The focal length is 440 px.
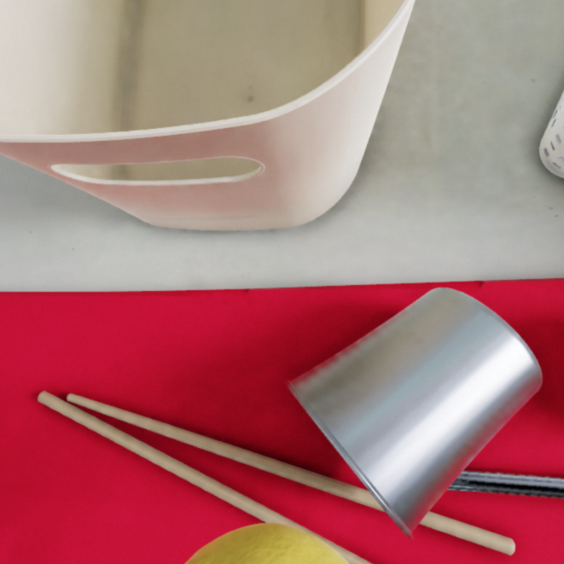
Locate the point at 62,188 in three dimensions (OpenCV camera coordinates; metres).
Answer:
(-0.146, -0.062, 0.280)

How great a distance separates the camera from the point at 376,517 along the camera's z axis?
0.750 feet

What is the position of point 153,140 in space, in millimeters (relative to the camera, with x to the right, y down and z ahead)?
(-37, -40, 123)

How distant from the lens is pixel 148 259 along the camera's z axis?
26.6 cm

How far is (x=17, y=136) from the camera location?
0.407 ft

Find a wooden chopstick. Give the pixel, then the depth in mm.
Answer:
[210, 444], 235 mm

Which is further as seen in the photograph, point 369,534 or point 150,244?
point 150,244

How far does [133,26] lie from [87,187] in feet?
0.542

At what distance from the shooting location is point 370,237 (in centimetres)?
25.1

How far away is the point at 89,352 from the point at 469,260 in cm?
22.0

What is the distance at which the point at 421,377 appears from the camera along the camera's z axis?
0.567ft

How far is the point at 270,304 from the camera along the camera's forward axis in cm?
24.8

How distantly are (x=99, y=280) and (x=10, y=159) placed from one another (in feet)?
0.373

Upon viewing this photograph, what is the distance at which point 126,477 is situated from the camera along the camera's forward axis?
0.806ft

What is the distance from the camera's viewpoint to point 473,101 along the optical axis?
25.4cm

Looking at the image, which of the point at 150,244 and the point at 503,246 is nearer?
the point at 503,246

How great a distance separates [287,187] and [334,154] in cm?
2.4

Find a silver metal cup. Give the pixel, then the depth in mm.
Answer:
[382, 395], 171 mm

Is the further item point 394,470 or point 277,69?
point 277,69
